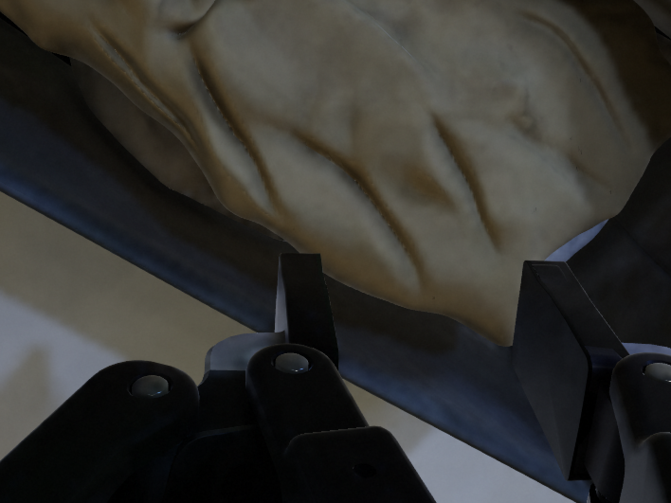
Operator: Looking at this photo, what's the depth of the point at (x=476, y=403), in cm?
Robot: 31.8 cm.
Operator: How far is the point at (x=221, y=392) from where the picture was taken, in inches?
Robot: 5.0 in.
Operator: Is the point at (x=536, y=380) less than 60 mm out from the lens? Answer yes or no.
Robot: No.
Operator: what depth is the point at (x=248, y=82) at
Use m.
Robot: 0.229 m.
